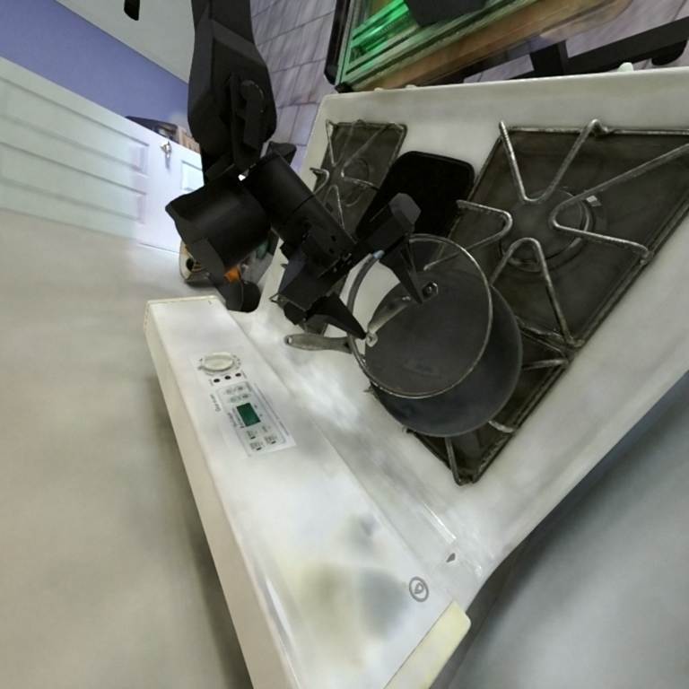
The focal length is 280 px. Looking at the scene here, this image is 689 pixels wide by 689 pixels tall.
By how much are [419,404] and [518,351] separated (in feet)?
0.52

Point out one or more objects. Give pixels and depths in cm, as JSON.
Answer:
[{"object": "stove grate", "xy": [563, 364], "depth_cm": 31.5}, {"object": "oven knob", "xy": [223, 360], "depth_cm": 49.7}]

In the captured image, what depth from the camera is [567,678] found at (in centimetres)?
15.0

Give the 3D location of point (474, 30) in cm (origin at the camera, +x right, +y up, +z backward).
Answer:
(23.8, 57.8, -51.4)

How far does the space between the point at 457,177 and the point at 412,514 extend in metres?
0.50

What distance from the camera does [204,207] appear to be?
0.23 m

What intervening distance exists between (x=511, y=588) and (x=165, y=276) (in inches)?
65.41

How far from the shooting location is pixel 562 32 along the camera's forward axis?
452 millimetres

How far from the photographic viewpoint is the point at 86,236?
146.3 cm

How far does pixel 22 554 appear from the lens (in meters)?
0.37

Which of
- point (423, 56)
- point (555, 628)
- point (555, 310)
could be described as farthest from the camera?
point (423, 56)

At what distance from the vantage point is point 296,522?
0.994ft

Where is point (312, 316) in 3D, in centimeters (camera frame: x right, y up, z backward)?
(-3.8, 3.3, -33.1)

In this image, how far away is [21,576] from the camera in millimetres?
352

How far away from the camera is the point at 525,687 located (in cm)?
17.8

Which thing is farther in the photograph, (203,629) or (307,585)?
(203,629)

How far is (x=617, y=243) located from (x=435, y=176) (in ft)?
0.87

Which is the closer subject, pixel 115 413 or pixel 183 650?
pixel 183 650
